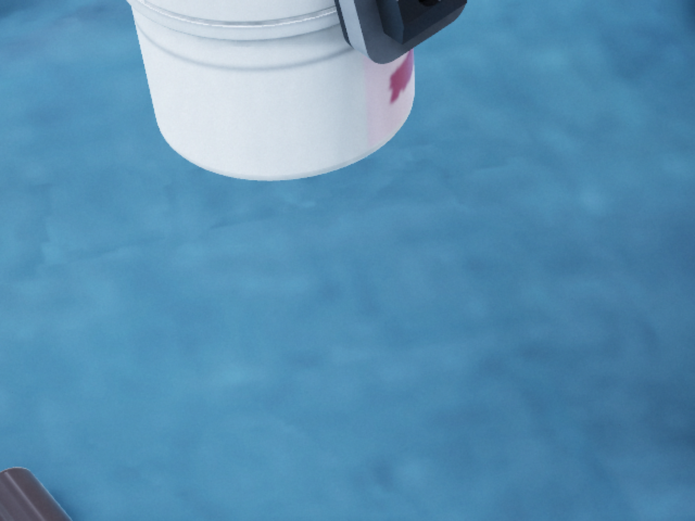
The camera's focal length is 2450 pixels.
> What's the camera depth reading for the point at <595, 181>?
68.6 centimeters
> Give me the range from the camera to the point at <374, 116>.
43.3 centimeters
> The point at <201, 473> closer than the point at <493, 124>? Yes or no?
yes
> Estimate the real-world distance between the point at <163, 190> and the point at <493, 124>.
9.8 centimeters
> What's the spatial distance between the point at <642, 195> and the point at <522, 76>?
5.9 centimeters
